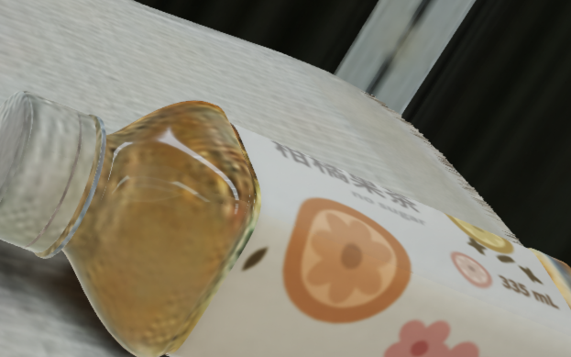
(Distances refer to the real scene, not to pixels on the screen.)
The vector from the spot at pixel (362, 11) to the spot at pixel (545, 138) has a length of 139 millimeters.
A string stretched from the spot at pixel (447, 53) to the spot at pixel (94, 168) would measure 617 millimeters.
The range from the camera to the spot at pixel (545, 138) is 1021 millimeters.
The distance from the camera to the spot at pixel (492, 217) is 707 millimeters.
